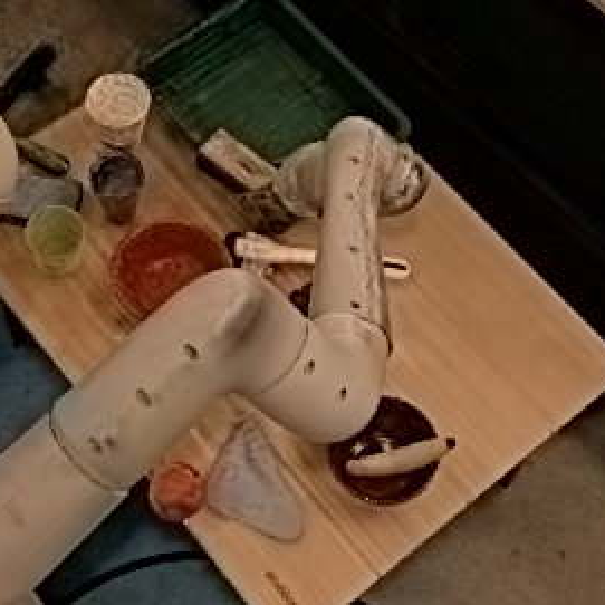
**Question:** Is the orange red round fruit at (170, 487)'s width bigger than 0.2m?
**Answer:** No.

**Question:** gripper aperture needed for the green cup at (45, 239), in m?
**Answer:** ~0.08m.

**Question:** Depth to the dark cup at (123, 168), please. In m, please.
**Answer:** ~2.18m.

**Question:** I want to know how far the white round container at (121, 92) is from the camera. In m, please.
**Answer:** ~2.25m.

